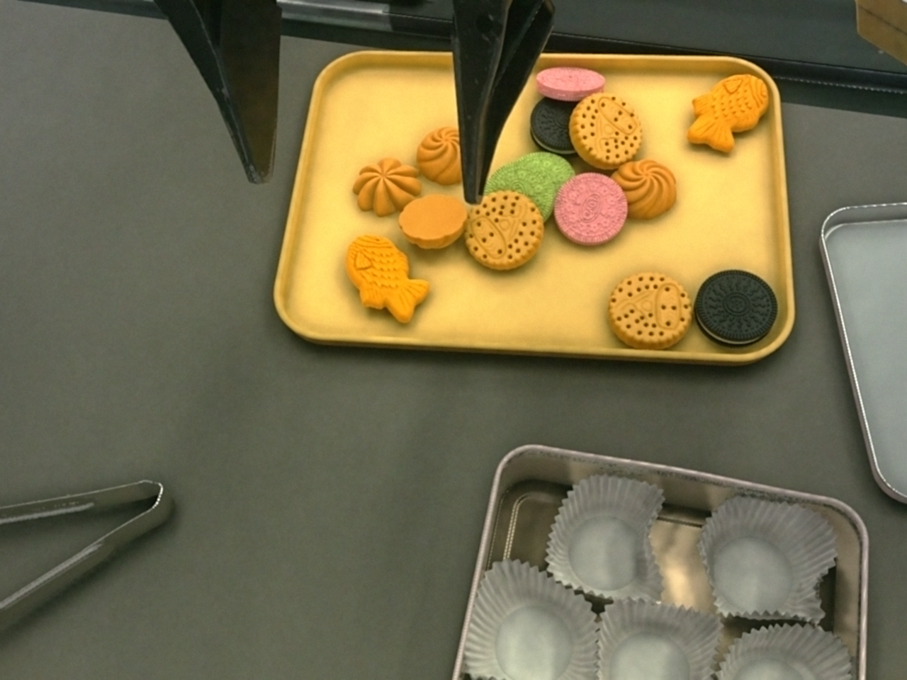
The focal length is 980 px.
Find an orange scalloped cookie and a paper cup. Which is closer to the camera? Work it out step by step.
Orange scalloped cookie: at (396, 184), depth ≈ 62.1 cm
Paper cup: at (772, 571), depth ≈ 51.1 cm
Depths: 51.1 < 62.1
Closer: paper cup
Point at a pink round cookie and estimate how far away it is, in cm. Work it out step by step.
Pixel: (586, 199)
Endpoints: (554, 208), (627, 208)
Apparent span = 627 - 554 = 73 px
Actual span ≈ 4.5 cm
Distance from the camera = focal length · actual span / apparent span = 980 · 4.5 / 73 = 60.4 cm
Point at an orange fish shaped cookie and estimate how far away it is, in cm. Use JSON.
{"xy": [366, 256], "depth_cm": 59.1}
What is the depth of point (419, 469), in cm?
55.2
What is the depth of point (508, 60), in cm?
36.0
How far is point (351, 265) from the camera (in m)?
0.59
